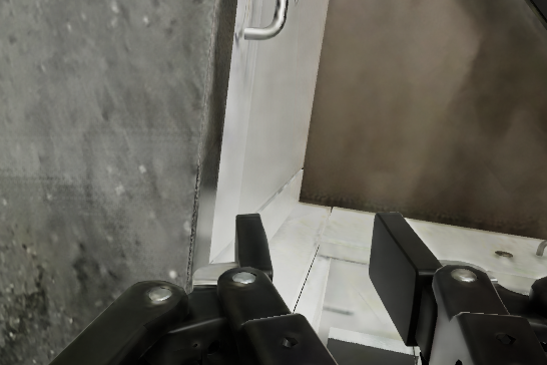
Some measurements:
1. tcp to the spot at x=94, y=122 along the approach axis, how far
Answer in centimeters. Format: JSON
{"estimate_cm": 12.6}
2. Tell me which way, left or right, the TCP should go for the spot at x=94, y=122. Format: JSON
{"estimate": "left"}
